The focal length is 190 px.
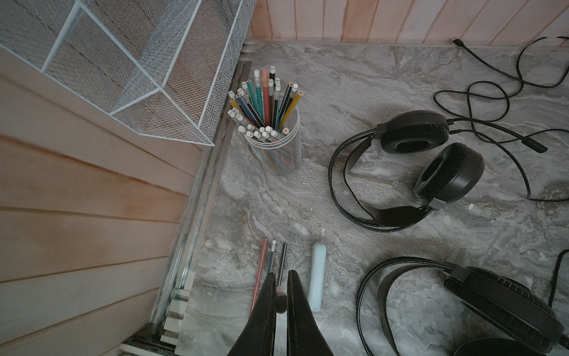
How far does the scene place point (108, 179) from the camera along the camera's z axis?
0.28 meters

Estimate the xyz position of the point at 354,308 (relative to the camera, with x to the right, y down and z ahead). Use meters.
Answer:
(0.117, 0.217, 0.309)

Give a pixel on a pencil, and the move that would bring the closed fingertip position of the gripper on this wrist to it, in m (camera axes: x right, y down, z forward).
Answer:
(265, 84), offset (-0.023, -0.175, 0.145)

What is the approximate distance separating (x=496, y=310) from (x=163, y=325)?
1.770 feet

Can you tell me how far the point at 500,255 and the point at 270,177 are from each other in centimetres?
41.6

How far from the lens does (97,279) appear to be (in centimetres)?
28.0

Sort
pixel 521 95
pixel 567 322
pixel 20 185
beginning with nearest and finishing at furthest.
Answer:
pixel 20 185, pixel 567 322, pixel 521 95

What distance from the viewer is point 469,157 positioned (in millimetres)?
260

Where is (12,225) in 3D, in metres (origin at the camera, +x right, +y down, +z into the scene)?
(-0.283, 0.049, 0.193)

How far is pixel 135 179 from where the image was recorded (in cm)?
31.9

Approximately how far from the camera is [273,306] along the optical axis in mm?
70

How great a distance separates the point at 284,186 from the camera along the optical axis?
0.38m

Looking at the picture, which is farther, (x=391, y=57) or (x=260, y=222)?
(x=391, y=57)

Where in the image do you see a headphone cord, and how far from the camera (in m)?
[557, 270], 0.293 m

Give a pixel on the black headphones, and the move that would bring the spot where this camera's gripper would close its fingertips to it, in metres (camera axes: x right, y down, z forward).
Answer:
[504, 298], offset (0.259, 0.087, 0.119)

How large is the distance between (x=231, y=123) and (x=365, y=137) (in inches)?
12.16

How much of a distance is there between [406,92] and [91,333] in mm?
715

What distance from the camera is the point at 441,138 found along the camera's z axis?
287 millimetres

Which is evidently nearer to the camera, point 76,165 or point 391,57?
point 76,165

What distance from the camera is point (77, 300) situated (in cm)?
25.8
